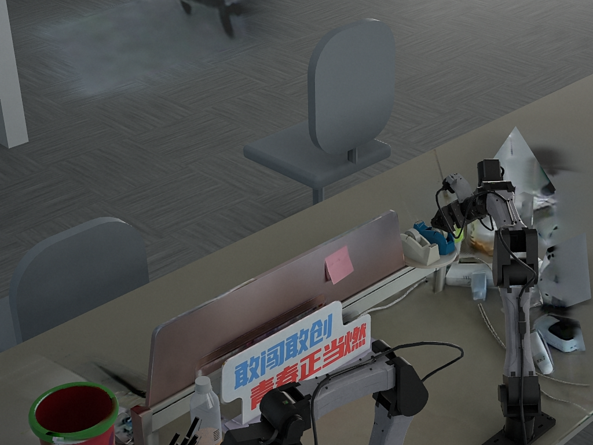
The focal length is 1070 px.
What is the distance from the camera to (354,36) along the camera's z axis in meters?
3.999

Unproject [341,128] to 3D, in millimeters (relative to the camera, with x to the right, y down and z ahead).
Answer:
(174, -362, 4129)

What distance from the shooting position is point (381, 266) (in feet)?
8.933

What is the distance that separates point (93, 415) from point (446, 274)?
1.097 metres

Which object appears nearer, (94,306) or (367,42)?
(94,306)

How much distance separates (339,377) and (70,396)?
73.7cm

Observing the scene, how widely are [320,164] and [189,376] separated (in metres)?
1.988

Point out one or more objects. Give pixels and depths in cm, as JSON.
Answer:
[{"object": "pale blue charger", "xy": [480, 292], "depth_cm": 288.5}, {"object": "white tape dispenser", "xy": [427, 258], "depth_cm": 276.2}]

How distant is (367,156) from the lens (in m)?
4.309

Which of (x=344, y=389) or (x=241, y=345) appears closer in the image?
(x=344, y=389)

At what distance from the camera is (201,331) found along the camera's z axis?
2.339m

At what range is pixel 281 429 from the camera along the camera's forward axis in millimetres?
1801

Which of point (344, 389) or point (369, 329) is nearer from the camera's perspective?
point (344, 389)

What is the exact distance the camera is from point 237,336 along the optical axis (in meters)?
2.427

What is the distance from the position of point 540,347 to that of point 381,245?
46.5 centimetres

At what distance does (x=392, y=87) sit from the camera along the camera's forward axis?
4.257 metres

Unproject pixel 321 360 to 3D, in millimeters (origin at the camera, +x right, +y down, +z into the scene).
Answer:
(59, 333, 2575)

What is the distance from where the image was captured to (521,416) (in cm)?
233.2
